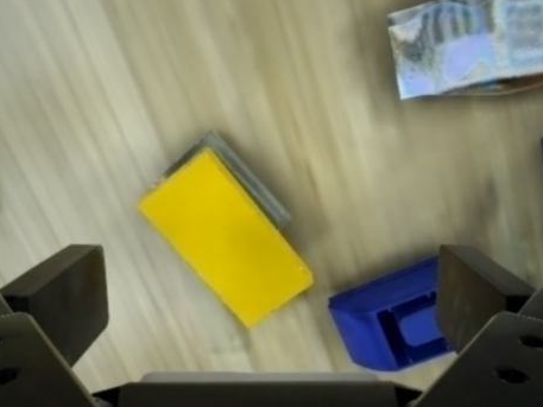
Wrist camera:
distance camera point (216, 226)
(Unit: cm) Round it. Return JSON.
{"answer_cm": 17}
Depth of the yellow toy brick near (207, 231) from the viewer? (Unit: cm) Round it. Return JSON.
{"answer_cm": 17}
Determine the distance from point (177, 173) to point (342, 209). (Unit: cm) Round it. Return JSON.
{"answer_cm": 7}
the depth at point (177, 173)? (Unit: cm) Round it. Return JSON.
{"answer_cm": 17}
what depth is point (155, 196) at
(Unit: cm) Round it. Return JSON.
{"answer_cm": 17}
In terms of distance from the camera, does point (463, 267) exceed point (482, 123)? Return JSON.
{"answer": false}
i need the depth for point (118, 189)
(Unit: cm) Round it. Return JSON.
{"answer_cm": 20}
